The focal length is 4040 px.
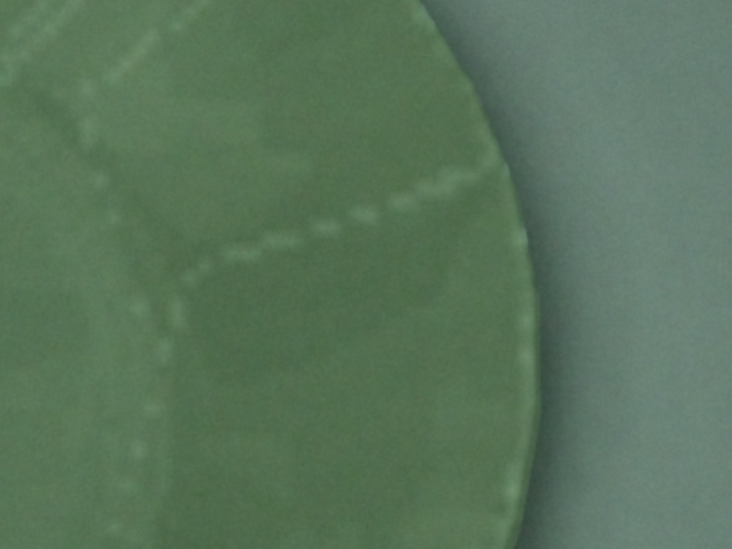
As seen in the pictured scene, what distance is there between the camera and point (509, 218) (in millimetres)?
377

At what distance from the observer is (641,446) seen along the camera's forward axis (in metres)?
0.383

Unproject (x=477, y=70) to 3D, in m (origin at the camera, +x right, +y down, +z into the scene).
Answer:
(0.011, -0.021, 0.408)

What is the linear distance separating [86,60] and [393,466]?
59 millimetres

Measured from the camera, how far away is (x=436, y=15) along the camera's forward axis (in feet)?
1.353

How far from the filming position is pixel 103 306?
38.6 cm

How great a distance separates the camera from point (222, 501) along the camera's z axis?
0.370m

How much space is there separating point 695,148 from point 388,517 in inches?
2.42

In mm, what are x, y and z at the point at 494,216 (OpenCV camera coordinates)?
(12, -5, 378)

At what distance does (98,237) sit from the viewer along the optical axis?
39.1cm

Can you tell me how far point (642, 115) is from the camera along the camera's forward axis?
40.6 centimetres

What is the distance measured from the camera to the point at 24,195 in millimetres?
394

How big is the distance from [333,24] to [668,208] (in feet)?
0.124

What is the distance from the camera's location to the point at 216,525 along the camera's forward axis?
36.9 cm

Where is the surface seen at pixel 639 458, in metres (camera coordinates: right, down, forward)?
(0.026, 0.017, 0.382)
